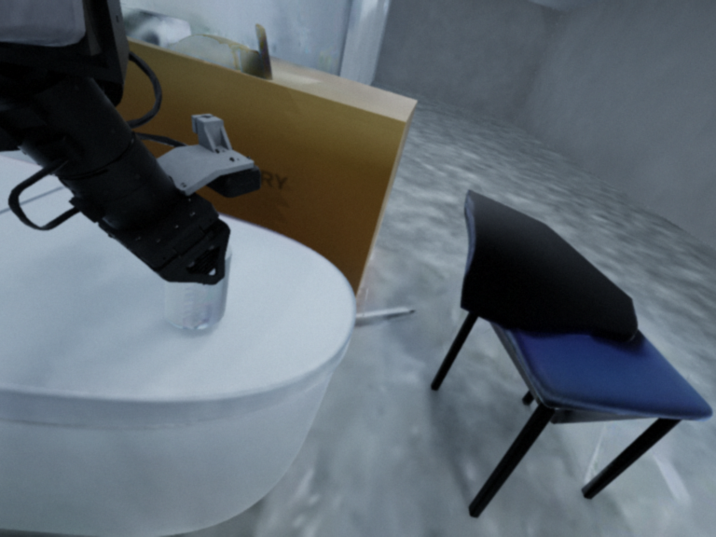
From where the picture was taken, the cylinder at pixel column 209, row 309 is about 14.5 in away.
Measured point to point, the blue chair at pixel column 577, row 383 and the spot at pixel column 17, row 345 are 29.4 in apart.
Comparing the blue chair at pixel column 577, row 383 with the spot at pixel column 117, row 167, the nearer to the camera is the spot at pixel column 117, row 167.
